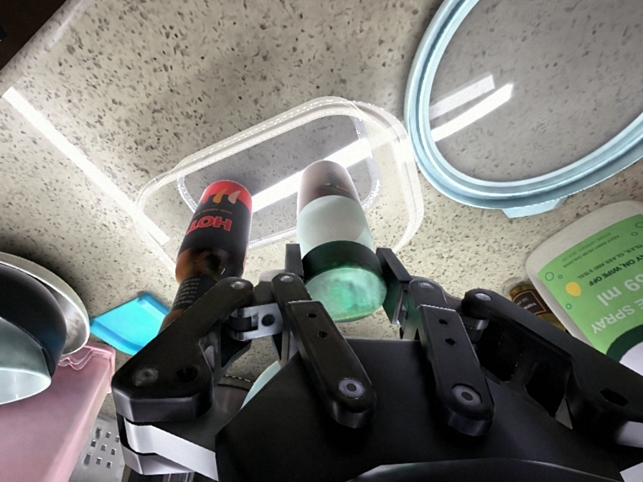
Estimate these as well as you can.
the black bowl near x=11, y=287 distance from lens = 30.0 cm
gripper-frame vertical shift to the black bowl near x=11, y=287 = down 8.0 cm
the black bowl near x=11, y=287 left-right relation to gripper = left
